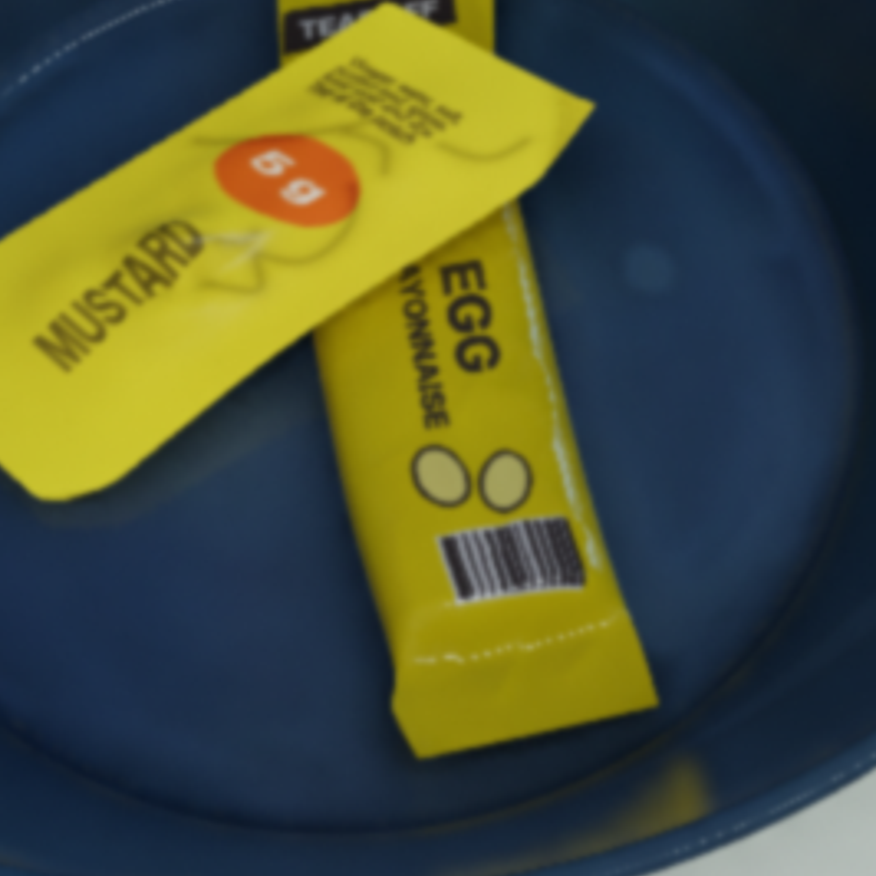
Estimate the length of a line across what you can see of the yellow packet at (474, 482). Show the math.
Physical size ~ 2.7 cm
Opposite edges: (349, 518), (579, 453)
Apparent size = sqrt((579 - 349)**2 + (518 - 453)**2) = 239 px
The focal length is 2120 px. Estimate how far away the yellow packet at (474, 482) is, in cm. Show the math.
Distance from the camera = focal length * physical size / apparent size = 2120 * 2.7 / 239 = 23.9 cm
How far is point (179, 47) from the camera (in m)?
0.270
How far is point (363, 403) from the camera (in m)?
0.244
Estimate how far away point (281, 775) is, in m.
0.232
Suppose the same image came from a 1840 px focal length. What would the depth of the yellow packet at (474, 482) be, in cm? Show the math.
Distance from the camera = focal length * physical size / apparent size = 1840 * 2.7 / 239 = 20.8 cm
